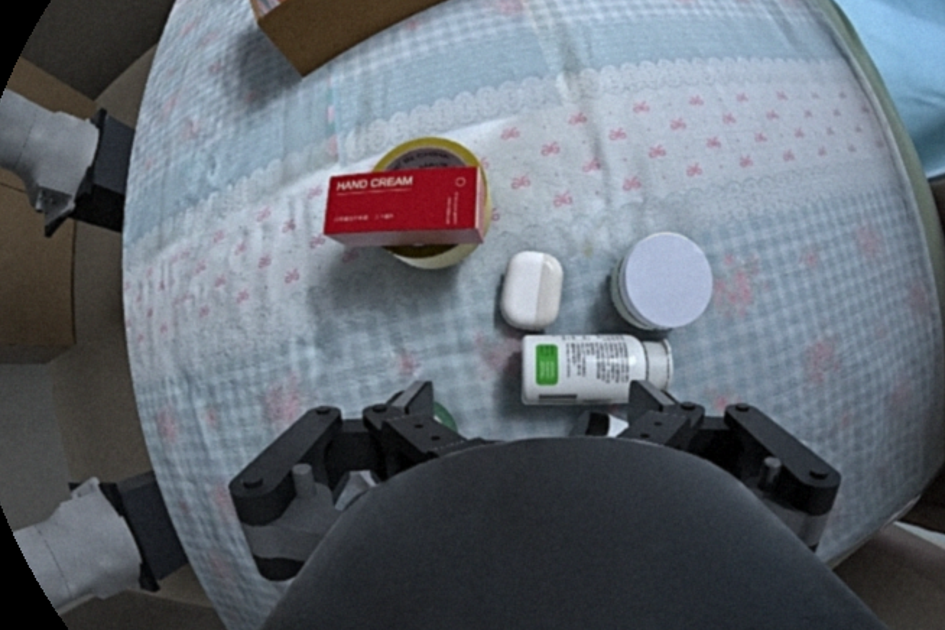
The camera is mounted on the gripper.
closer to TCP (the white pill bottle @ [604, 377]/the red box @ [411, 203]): The white pill bottle
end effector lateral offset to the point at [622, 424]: Right: 7 cm
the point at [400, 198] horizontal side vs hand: Left
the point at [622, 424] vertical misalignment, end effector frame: Down: 5 cm
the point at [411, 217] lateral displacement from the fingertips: Left: 7 cm
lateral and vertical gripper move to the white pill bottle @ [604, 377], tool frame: Right: 5 cm, down: 1 cm
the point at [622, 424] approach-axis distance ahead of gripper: 8 cm
